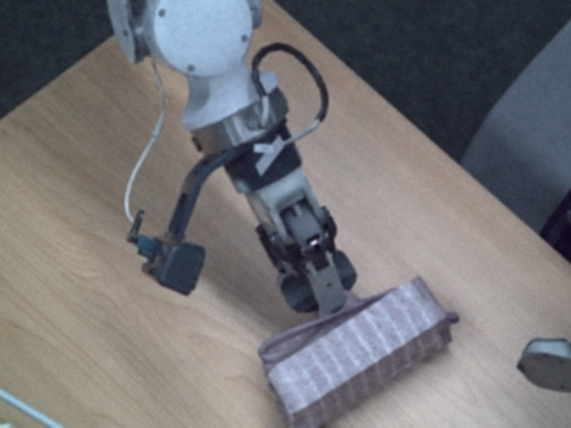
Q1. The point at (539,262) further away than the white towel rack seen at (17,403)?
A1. yes

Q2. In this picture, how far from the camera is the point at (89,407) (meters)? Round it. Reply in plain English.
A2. About 1.7 m from the camera.

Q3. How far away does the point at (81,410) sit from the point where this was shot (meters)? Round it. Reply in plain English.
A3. That's 1.7 m.

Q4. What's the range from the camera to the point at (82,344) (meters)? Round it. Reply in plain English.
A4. It's about 1.7 m away.

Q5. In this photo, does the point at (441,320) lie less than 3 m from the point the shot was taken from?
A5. yes

